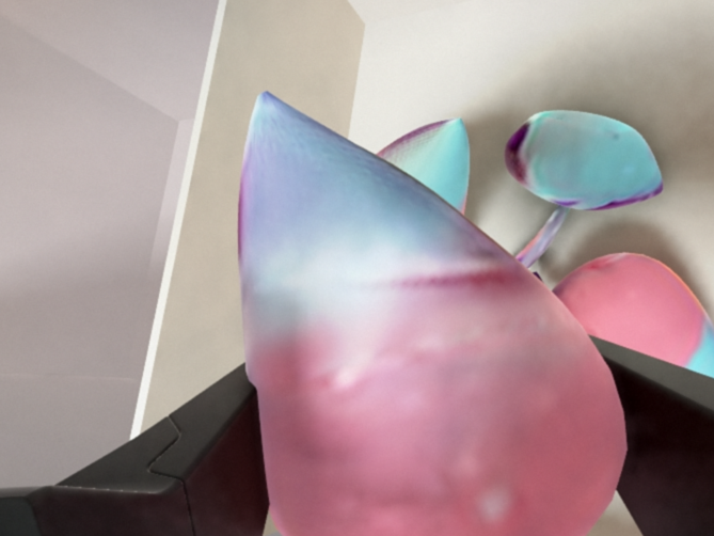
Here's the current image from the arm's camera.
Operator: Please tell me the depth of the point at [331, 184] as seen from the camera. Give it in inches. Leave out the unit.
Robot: 3.1
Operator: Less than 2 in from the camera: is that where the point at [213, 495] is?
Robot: no
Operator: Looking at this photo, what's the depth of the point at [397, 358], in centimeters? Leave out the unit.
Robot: 7.2
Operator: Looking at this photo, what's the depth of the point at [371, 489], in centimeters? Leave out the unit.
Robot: 7.3
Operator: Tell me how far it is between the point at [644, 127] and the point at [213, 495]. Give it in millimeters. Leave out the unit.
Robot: 323
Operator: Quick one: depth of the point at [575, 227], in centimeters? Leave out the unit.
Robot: 31.0
